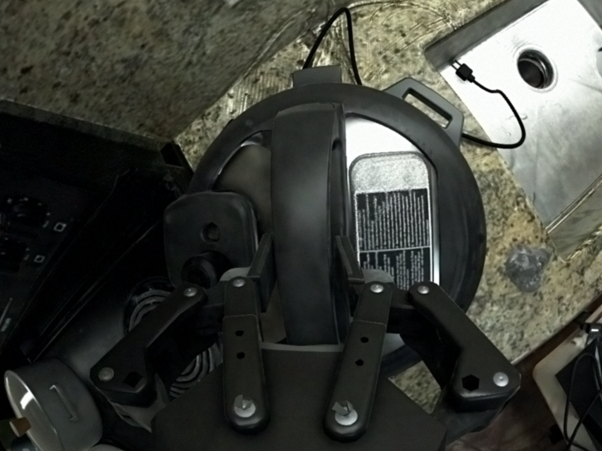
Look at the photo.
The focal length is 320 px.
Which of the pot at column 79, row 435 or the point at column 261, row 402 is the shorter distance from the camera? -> the point at column 261, row 402
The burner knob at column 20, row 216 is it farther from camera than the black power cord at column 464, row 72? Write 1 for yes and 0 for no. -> 0
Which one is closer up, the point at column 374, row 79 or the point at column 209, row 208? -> the point at column 209, row 208
